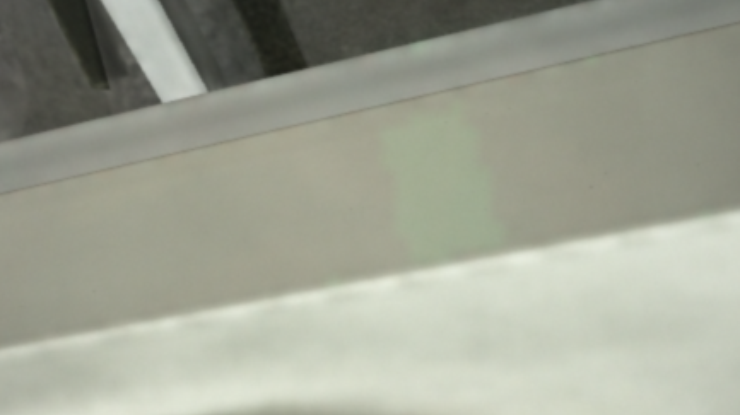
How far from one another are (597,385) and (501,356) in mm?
12

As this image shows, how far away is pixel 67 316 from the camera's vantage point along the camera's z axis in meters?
0.090

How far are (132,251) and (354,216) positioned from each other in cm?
2.5

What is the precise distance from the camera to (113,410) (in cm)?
9.8

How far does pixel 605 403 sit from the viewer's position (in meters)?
0.099

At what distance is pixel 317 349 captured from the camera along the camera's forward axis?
0.090 meters

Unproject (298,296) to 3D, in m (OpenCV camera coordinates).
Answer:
(-0.007, 0.008, 0.084)

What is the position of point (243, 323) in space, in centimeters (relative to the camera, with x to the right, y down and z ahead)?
(-1.2, 1.1, 8.7)

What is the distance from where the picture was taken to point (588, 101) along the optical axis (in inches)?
3.57

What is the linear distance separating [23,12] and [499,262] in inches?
40.01

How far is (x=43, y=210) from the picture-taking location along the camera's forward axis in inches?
4.08

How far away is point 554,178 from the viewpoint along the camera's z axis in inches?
3.33

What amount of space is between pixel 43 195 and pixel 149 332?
29mm

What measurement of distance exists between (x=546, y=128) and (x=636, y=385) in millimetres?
29

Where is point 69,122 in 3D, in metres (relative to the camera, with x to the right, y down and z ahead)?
(-0.380, -0.108, 1.108)

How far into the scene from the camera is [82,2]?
977 millimetres

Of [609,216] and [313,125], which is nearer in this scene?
[609,216]

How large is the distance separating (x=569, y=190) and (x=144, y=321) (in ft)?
0.140

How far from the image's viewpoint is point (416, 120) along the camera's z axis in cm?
9.6
